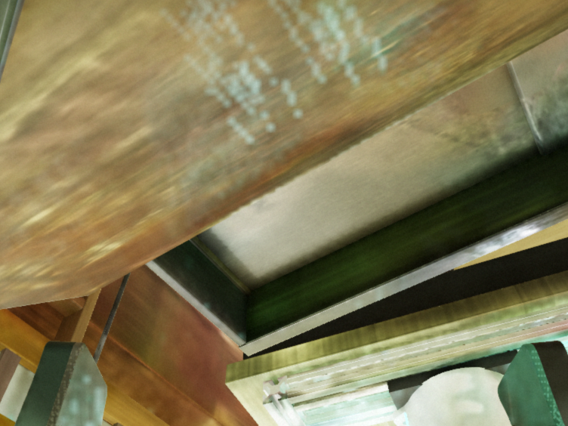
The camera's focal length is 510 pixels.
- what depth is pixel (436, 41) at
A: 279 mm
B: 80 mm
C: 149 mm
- A
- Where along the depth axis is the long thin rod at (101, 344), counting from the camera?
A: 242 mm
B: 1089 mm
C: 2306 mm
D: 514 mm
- B
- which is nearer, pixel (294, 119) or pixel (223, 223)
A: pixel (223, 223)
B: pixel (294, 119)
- B
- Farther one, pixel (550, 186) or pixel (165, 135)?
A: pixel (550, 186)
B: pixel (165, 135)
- A
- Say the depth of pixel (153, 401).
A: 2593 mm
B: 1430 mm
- B
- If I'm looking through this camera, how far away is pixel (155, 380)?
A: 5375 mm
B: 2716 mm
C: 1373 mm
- C
